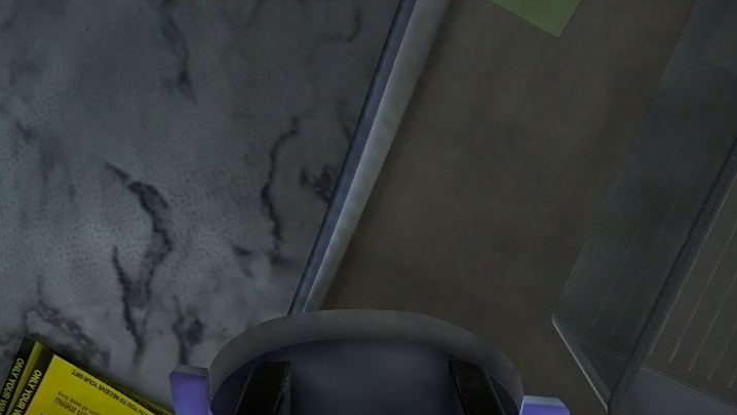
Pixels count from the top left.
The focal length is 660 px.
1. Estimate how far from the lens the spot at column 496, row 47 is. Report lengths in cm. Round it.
The spot at column 496, row 47 sits about 32 cm away.
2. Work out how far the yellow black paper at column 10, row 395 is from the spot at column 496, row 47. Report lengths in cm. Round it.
Approximately 32 cm.
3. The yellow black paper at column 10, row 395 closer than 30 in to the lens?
Yes.
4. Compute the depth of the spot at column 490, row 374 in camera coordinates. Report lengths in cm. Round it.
It's 12 cm away.
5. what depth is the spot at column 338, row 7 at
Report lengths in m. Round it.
Close to 0.33 m.
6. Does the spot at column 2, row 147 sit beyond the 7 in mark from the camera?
Yes.
